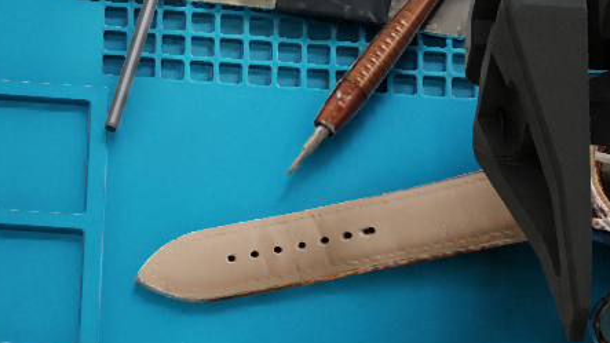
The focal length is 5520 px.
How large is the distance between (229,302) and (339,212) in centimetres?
4.0

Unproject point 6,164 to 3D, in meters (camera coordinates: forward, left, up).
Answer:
(1.480, 0.080, 0.002)

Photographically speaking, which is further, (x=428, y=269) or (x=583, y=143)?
(x=428, y=269)

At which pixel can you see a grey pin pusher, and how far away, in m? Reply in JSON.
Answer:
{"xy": [143, 26], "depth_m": 1.501}

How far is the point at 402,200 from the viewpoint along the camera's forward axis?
1479 mm

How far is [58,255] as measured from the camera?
1466 millimetres

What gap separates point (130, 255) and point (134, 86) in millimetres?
54

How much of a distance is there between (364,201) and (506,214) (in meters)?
0.038

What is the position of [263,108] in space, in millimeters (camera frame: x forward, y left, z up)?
(1497, 11, 17)

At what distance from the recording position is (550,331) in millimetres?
1467

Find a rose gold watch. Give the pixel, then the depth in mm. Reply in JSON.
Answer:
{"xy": [471, 208], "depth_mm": 1478}

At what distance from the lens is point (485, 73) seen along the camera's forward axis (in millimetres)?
1347

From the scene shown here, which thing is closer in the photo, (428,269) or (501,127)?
(501,127)

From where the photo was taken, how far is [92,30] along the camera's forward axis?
1506mm

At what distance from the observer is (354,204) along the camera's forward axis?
1478 mm

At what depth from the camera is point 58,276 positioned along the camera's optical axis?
1463 mm

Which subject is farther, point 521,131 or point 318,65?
point 318,65

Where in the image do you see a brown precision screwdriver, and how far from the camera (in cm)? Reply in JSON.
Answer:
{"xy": [353, 97], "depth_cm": 149.1}

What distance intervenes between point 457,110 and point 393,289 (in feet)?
0.199

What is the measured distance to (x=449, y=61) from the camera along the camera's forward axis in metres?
1.510
